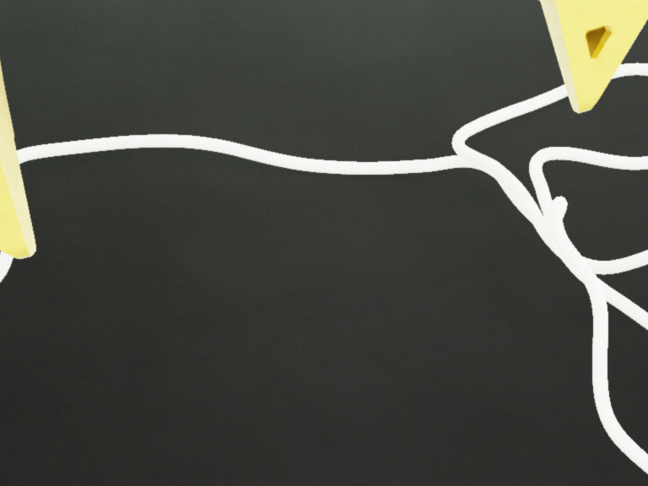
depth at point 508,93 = 27.1 in
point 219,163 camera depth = 26.0 in
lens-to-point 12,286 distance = 24.4 in
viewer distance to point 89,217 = 25.3 in
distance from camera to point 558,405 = 23.3 in
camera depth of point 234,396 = 23.3 in
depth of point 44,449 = 22.7 in
